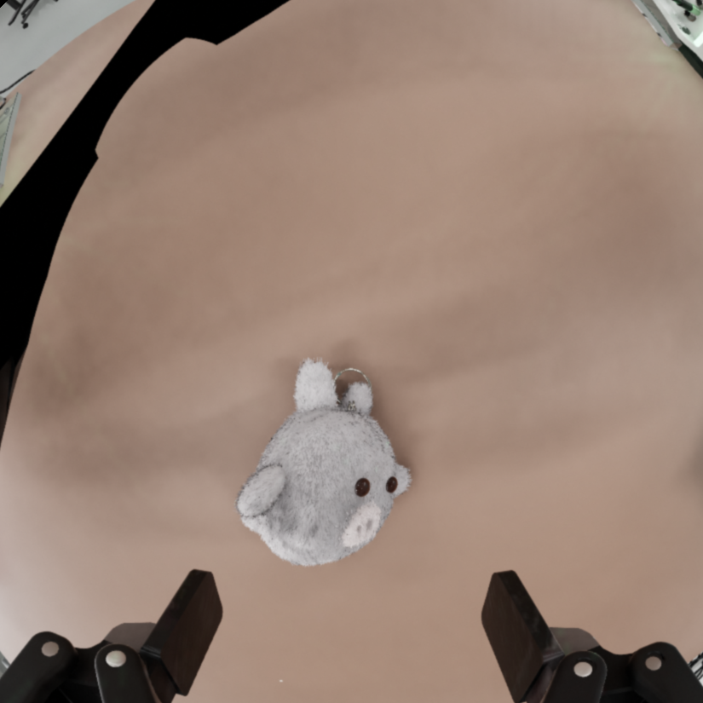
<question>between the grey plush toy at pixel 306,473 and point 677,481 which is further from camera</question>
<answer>point 677,481</answer>
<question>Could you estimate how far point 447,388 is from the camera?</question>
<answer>about 21.6 cm</answer>
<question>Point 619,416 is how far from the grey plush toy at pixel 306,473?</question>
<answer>about 23.7 cm</answer>
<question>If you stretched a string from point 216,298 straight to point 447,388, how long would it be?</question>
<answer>about 16.5 cm</answer>
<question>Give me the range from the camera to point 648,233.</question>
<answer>about 20.0 cm</answer>
